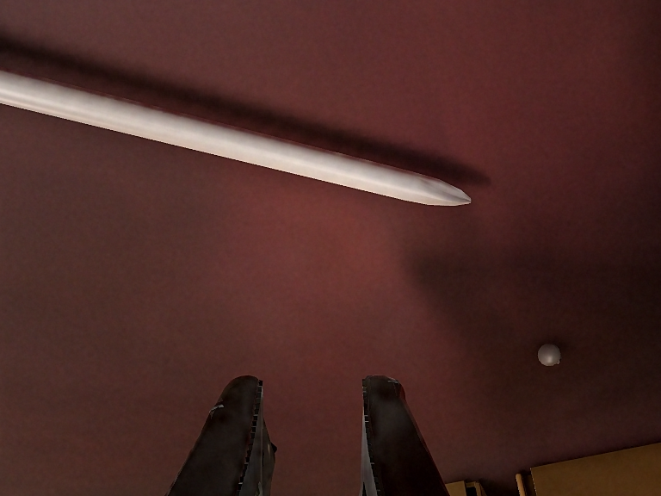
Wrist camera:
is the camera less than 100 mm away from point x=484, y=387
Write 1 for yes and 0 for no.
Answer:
0
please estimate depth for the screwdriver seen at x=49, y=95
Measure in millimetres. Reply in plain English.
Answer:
I'd estimate 106 mm.
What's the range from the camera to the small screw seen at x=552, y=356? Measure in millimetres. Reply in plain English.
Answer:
Roughly 179 mm.
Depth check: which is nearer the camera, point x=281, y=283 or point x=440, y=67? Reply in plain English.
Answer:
Closer: point x=440, y=67
